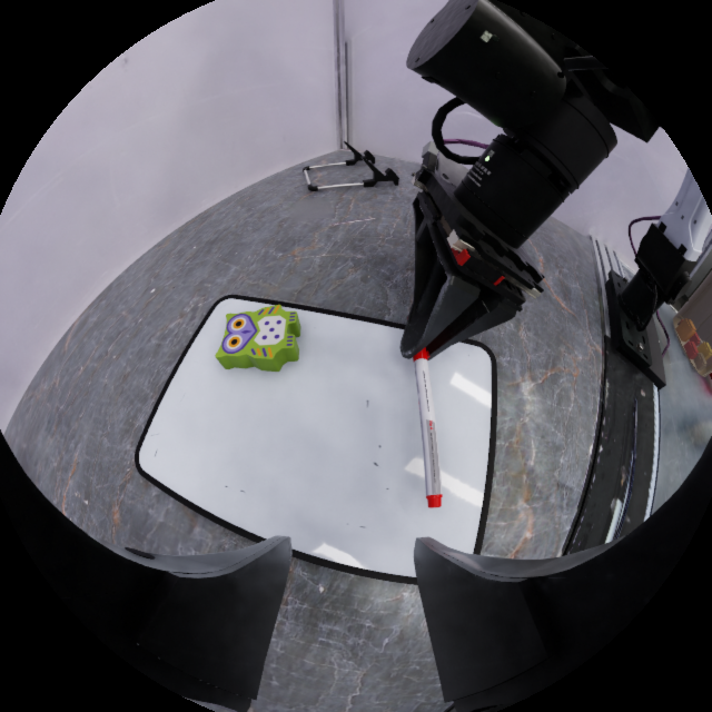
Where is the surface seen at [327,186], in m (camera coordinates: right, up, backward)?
(-0.053, 0.315, -0.418)

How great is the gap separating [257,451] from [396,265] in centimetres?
24.7

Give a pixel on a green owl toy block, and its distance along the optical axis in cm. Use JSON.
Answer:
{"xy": [245, 332], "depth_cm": 21.4}

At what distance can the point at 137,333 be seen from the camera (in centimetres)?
25.1

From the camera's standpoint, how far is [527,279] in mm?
129

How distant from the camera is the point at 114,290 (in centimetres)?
30.3

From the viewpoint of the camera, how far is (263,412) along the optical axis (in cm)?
20.0

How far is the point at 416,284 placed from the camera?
0.180 metres

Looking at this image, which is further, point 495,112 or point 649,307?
point 649,307

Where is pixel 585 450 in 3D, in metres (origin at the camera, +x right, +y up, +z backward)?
(0.221, -0.091, -0.174)

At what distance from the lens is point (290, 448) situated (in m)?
0.184

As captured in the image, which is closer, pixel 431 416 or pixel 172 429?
pixel 431 416

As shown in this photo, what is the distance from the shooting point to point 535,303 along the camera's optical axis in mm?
271

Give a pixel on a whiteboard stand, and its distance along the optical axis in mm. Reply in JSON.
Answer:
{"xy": [395, 179], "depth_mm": 424}

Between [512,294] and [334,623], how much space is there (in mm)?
249

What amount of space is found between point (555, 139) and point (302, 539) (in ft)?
0.926

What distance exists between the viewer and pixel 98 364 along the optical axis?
22.7cm

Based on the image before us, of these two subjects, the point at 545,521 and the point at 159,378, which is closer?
the point at 545,521

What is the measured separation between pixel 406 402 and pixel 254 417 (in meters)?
0.123
